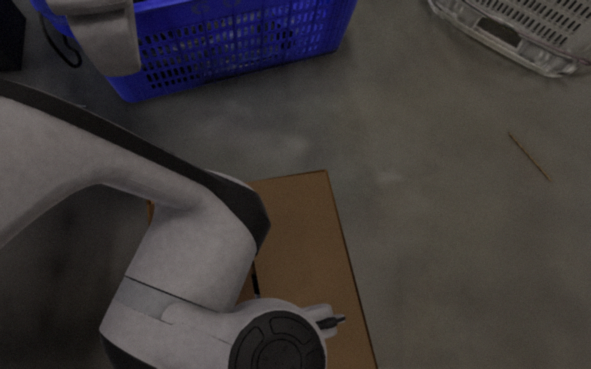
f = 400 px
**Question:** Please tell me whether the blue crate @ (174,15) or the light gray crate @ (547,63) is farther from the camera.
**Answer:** light gray crate

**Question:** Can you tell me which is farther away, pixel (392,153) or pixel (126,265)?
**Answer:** pixel (392,153)

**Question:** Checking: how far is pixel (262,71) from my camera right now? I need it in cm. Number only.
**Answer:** 94.0

